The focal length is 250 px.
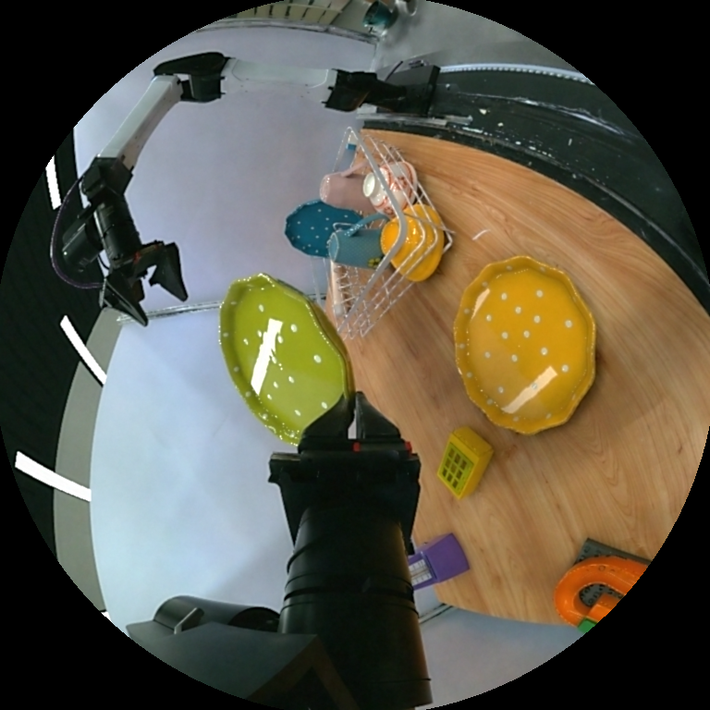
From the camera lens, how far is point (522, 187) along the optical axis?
0.637 ft

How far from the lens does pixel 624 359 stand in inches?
5.08

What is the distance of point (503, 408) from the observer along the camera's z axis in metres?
0.27

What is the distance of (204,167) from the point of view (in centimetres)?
50.1

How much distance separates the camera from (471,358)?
314 mm

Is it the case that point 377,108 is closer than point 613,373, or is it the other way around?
point 613,373

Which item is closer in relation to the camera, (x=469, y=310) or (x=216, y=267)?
(x=469, y=310)

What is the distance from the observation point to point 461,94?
204mm

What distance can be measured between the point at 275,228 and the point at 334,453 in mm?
852

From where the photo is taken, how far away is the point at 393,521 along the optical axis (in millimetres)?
105

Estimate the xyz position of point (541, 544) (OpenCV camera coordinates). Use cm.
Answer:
(24.7, 25.1, 19.5)

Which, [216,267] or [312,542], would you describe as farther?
[216,267]

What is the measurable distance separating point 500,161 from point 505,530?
507 mm

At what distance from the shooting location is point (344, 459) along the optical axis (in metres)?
0.12

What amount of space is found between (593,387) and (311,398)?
287mm

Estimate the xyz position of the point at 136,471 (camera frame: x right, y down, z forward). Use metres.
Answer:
(-0.618, 0.328, 0.457)

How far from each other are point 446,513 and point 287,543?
380 millimetres
